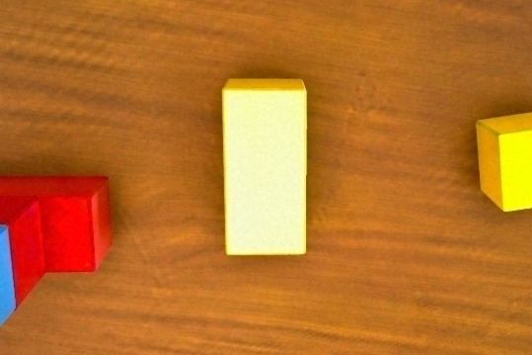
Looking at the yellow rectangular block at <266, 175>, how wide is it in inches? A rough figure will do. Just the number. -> 1
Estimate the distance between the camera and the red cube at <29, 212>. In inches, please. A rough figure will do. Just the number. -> 9
